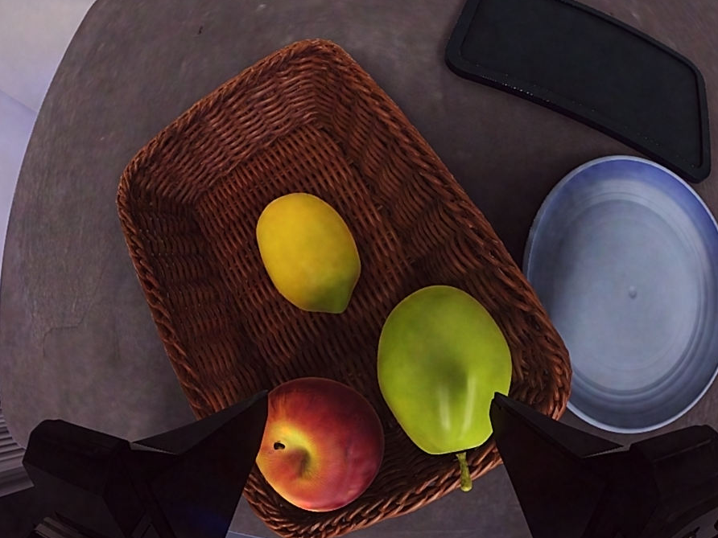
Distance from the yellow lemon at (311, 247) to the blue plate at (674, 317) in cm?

distance from the blue plate at (674, 317) to the yellow lemon at (311, 247) is roughly 27.1 cm

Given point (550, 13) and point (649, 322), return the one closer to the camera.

Of point (550, 13) and point (649, 322), the camera is closer to point (649, 322).

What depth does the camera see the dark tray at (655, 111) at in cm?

In camera coordinates, the dark tray at (655, 111) has a depth of 22.0 cm.

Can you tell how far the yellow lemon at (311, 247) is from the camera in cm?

The camera sees the yellow lemon at (311, 247) at a depth of 18.2 cm.

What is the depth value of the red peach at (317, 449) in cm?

Seen from the camera, the red peach at (317, 449) lies at a depth of 15.3 cm.

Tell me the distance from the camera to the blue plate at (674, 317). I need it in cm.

Measured from the camera, the blue plate at (674, 317) is 19.7 cm away.

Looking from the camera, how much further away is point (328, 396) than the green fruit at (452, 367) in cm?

The extra depth of point (328, 396) over the green fruit at (452, 367) is 2.1 cm.

